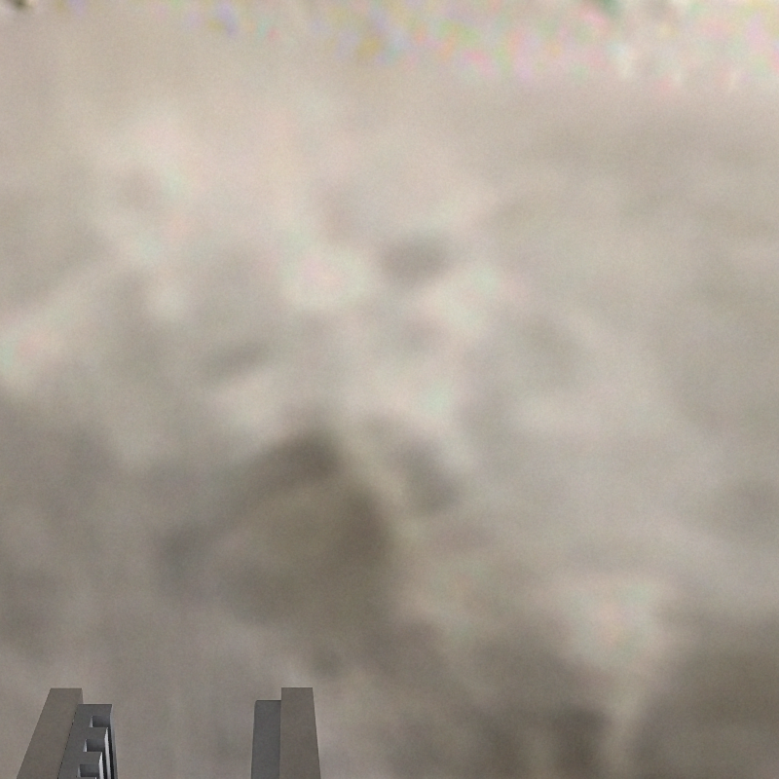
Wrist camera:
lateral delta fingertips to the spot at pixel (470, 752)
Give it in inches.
right by 1.9 inches
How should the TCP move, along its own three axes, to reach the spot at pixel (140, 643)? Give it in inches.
left by 0.7 inches, down by 1.9 inches, forward by 3.6 inches
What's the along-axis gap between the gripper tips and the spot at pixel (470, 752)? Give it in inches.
3.2 inches
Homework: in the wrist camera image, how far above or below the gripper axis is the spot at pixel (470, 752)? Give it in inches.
down by 2.7 inches
